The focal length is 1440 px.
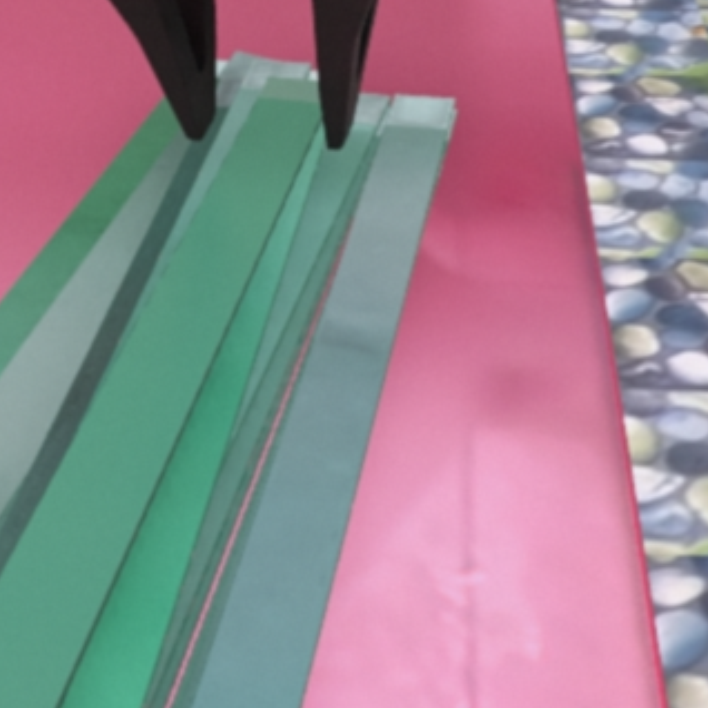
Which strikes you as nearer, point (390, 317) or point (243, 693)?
point (243, 693)

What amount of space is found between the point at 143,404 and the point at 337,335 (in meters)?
0.048

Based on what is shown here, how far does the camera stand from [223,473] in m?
0.267

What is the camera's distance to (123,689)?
21.9 cm

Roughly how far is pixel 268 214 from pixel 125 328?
0.050m

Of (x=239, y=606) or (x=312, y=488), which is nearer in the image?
(x=239, y=606)

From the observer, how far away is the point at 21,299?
1.049 ft

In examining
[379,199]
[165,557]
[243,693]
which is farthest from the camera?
[379,199]

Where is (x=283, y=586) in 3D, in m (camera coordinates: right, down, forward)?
(-0.012, 0.039, 0.239)

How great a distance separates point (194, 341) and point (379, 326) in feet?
0.132

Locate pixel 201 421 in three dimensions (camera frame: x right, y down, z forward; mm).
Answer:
(-29, 13, 273)

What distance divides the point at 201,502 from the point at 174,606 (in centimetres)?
2.5

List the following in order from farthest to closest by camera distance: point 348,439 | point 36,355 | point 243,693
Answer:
point 36,355 → point 348,439 → point 243,693

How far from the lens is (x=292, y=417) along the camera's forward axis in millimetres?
277

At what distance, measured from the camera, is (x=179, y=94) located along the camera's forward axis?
32.2 cm

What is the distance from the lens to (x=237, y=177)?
342 millimetres

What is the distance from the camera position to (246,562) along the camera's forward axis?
0.244m

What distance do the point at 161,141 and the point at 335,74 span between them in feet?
0.282

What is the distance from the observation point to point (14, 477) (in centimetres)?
27.0

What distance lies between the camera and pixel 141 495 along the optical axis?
0.817 ft

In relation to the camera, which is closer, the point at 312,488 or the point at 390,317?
the point at 312,488

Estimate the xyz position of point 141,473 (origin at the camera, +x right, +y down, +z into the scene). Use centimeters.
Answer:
(-3.7, 2.1, 25.4)

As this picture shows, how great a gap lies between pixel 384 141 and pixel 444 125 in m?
0.018
